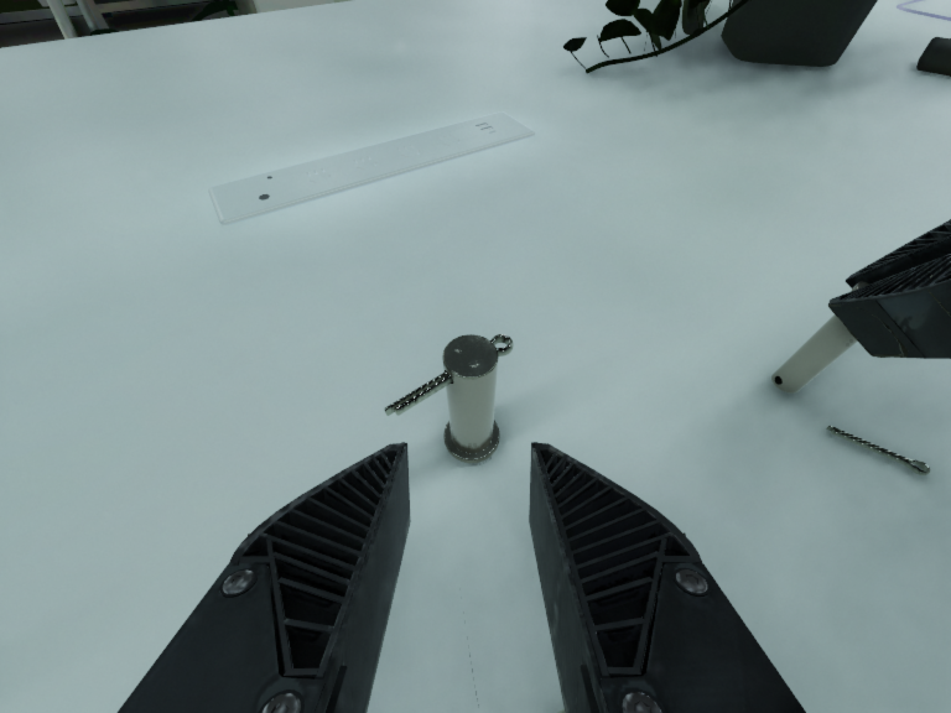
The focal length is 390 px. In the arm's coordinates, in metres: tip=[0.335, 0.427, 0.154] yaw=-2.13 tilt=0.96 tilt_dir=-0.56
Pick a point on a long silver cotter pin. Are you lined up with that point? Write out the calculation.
Long silver cotter pin: at (430, 389)
Where the gripper would land if it went straight down: (471, 533)
Error right in the picture ≈ -0.014 m
Error up in the picture ≈ 0.031 m
Picture right, in the arm's axes = (cos(yaw), sin(yaw)) = (cos(-2.13), sin(-2.13)) = (-0.531, -0.848)
Picture up, in the arm's axes = (-sin(yaw), cos(yaw)) = (0.848, -0.531)
Move = error right × picture right + error up × picture up = -0.014 × (-0.531, -0.848) + 0.031 × (0.848, -0.531) = (0.034, -0.005) m
Target = tip + move = (0.335, 0.427) + (0.034, -0.005) = (0.369, 0.422) m
Length of the move = √(0.034² + (-0.005)²) = 0.034 m
Lined up (within 0.02 m)? 0.034 ≥ 0.02, so no
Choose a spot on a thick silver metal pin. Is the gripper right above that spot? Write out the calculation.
Thick silver metal pin: at (473, 396)
Where the gripper would land if it went straight down: (471, 533)
Error right in the picture ≈ 0.000 m
Error up in the picture ≈ 0.033 m
Picture right, in the arm's axes = (cos(yaw), sin(yaw)) = (cos(-2.13), sin(-2.13)) = (-0.531, -0.848)
Picture up, in the arm's axes = (-sin(yaw), cos(yaw)) = (0.848, -0.531)
Move = error right × picture right + error up × picture up = 0.000 × (-0.531, -0.848) + 0.033 × (0.848, -0.531) = (0.028, -0.018) m
Target = tip + move = (0.335, 0.427) + (0.028, -0.018) = (0.363, 0.409) m
Length of the move = √(0.028² + (-0.018)²) = 0.033 m
Lined up (within 0.02 m)? 0.033 ≥ 0.02, so no
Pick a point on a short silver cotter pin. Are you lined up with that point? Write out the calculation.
Short silver cotter pin: at (840, 435)
Where the gripper would land if it went straight down: (471, 533)
Error right in the picture ≈ 0.174 m
Error up in the picture ≈ 0.044 m
Picture right, in the arm's axes = (cos(yaw), sin(yaw)) = (cos(-2.13), sin(-2.13)) = (-0.531, -0.848)
Picture up, in the arm's axes = (-sin(yaw), cos(yaw)) = (0.848, -0.531)
Move = error right × picture right + error up × picture up = 0.174 × (-0.531, -0.848) + 0.044 × (0.848, -0.531) = (-0.055, -0.171) m
Target = tip + move = (0.335, 0.427) + (-0.055, -0.171) = (0.280, 0.256) m
Length of the move = √((-0.055)² + (-0.171)²) = 0.180 m
Lined up (within 0.02 m)? 0.180 ≥ 0.02, so no
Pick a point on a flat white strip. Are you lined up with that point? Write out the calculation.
Flat white strip: at (249, 199)
Where the gripper would land if it went straight down: (471, 533)
Error right in the picture ≈ -0.177 m
Error up in the picture ≈ 0.245 m
Picture right, in the arm's axes = (cos(yaw), sin(yaw)) = (cos(-2.13), sin(-2.13)) = (-0.531, -0.848)
Picture up, in the arm's axes = (-sin(yaw), cos(yaw)) = (0.848, -0.531)
Move = error right × picture right + error up × picture up = -0.177 × (-0.531, -0.848) + 0.245 × (0.848, -0.531) = (0.302, 0.020) m
Target = tip + move = (0.335, 0.427) + (0.302, 0.020) = (0.637, 0.447) m
Length of the move = √(0.302² + 0.020²) = 0.303 m
Lined up (within 0.02 m)? 0.303 ≥ 0.02, so no
